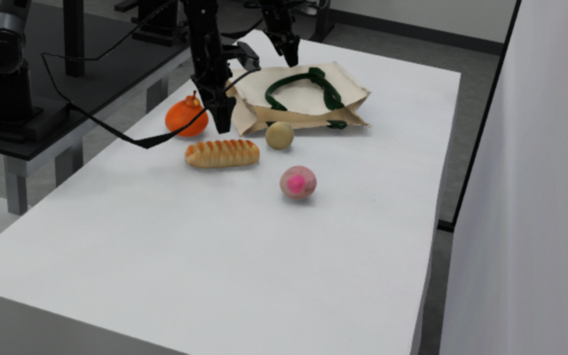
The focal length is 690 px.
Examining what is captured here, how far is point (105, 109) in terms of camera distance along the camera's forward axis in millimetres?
1395

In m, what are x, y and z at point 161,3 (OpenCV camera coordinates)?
(-0.296, -0.417, 1.654)

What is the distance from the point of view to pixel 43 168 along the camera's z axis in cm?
270.0

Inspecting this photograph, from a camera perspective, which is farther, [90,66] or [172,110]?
[90,66]

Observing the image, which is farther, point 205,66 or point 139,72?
point 139,72

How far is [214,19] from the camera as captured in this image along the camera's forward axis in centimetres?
119.6

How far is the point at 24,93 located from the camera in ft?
3.83

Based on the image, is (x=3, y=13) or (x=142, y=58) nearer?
(x=3, y=13)

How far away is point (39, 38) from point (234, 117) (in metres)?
0.51

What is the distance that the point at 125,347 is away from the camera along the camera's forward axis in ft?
3.04

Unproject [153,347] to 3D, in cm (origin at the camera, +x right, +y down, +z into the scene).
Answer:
(-17.3, 22.6, 91.3)

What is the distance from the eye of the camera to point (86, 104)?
52.91 inches

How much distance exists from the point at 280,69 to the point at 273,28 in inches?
6.22

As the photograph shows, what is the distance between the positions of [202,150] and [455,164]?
2.09m

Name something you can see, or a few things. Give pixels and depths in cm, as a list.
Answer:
- brown potato (276,139): 142.4 cm
- ridged bread (200,152): 131.4 cm
- peach (295,180): 123.6 cm

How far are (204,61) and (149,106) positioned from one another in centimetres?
49.9

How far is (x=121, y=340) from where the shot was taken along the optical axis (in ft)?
3.03

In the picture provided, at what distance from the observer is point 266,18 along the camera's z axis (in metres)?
1.52
